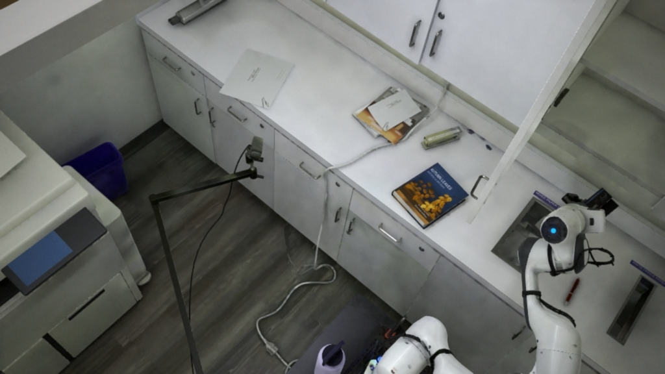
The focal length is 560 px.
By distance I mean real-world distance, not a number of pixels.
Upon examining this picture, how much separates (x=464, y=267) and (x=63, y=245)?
1.445 metres

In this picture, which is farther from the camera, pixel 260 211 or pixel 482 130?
pixel 260 211

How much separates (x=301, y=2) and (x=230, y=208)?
1.189m

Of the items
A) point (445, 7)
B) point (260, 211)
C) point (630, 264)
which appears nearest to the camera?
point (445, 7)

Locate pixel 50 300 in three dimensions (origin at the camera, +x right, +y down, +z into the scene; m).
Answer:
(-1.084, 0.435, 2.153)

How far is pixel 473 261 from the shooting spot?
2141 mm

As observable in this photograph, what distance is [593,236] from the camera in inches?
88.73

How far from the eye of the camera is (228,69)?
8.388 ft

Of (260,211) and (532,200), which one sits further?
(260,211)

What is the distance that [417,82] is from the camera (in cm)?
253.5

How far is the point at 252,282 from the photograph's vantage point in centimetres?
293.6

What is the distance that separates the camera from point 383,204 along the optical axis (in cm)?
224.6

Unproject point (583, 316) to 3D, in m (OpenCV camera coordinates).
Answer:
(0.922, 0.476, 2.060)

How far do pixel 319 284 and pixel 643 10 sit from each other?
193.0 cm

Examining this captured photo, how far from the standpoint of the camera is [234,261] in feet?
9.802

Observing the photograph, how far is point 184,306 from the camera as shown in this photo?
5.317ft

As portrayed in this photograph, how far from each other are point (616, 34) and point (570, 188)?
81.4 centimetres
